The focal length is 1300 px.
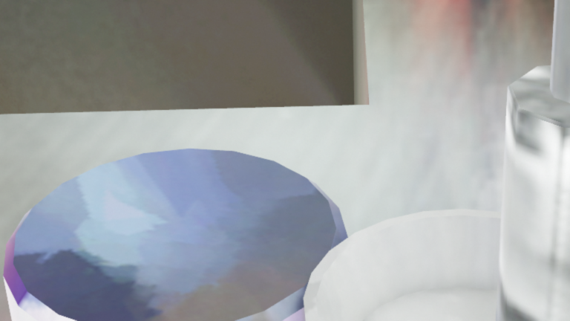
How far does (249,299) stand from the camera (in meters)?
0.418

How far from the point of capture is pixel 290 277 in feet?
1.402

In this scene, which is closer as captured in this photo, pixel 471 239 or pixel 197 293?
pixel 197 293

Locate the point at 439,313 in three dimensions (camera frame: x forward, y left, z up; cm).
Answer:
(44.4, -5.2, -5.2)

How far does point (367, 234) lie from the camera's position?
0.444 m

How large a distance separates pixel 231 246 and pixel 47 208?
73 millimetres

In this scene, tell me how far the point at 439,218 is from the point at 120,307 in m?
0.115

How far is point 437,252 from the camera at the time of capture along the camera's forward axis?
454mm

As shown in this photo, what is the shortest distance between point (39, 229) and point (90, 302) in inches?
1.93

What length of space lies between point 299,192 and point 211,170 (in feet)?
0.121

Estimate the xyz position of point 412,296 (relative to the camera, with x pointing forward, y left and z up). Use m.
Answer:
(0.453, -0.044, -0.047)

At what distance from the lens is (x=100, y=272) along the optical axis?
1.425 feet

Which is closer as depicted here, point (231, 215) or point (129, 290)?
point (129, 290)

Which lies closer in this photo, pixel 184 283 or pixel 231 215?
pixel 184 283

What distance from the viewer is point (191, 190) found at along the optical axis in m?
0.475

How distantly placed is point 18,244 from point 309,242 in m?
0.101

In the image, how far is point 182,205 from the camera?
46.7 centimetres

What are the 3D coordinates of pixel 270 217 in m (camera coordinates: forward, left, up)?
(0.458, 0.005, -0.020)

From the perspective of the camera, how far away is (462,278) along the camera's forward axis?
456 mm

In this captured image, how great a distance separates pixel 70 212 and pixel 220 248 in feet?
0.199

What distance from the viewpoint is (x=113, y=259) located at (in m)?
0.440
